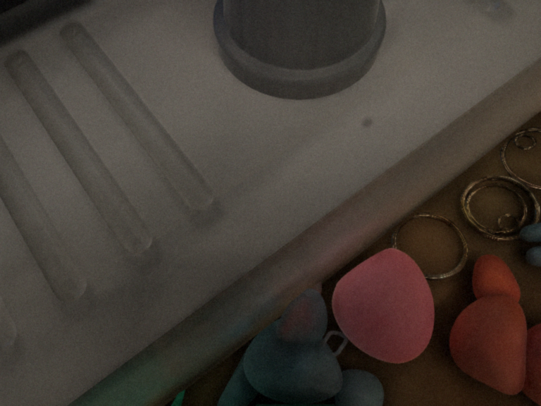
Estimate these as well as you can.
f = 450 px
Camera distance of the pink rounded toy @ (388, 325) (centimetres)? Reply in plain English. -> I'd estimate 15.9 cm.
Let me know the depth of the key ring @ (489, 232). I need it in centimetres. Reply in plain English. -> 20.7 cm or so.
Say the depth of the surface at (438, 146). I need it in centimetres. Reply in plain English. -> I'd say 14.4 cm.
How far into the scene is the surface at (287, 66), counting from the camera (centimetres)? Reply in plain English. -> About 11.9 cm from the camera.
How far back from the lens is the surface at (258, 296) (centimetres)? Reply in plain English. -> It's roughly 14.9 cm from the lens.
I need to know: is the surface at (10, 376) over 5.8 cm from the camera? -> yes
Between the surface at (287, 66) and the key ring @ (489, 232), how far is it (centimetres)? Reply in plain English. -> Best guess: 14.0 cm.
